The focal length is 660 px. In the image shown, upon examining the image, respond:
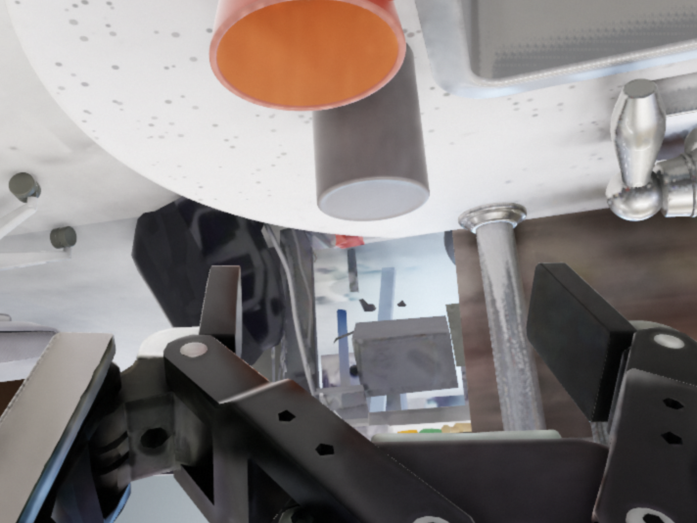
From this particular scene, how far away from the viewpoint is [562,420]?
42.3 centimetres

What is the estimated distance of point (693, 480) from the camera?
0.085 metres

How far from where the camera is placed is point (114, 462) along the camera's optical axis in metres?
0.113

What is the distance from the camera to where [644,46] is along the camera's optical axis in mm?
278

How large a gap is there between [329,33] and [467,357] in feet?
0.913

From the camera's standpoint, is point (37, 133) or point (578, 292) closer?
point (578, 292)

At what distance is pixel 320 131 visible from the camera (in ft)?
0.819

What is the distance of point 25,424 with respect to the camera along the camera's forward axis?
8.7 centimetres

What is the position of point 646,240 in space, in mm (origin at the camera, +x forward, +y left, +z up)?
(441, -192, 14)

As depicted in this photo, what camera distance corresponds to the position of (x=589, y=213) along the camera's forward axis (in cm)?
45.5

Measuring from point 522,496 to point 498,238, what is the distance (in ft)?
1.154

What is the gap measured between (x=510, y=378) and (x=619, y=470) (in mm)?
324

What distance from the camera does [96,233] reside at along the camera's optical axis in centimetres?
196.8

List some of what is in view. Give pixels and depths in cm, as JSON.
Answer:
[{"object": "tap lever", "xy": [632, 150], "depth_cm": 28.3}]

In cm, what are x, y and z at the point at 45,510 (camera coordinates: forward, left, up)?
(8.3, 3.9, -3.2)

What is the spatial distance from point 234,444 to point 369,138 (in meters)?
0.159

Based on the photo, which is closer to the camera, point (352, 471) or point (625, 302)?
point (352, 471)

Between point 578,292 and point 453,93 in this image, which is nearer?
point 578,292
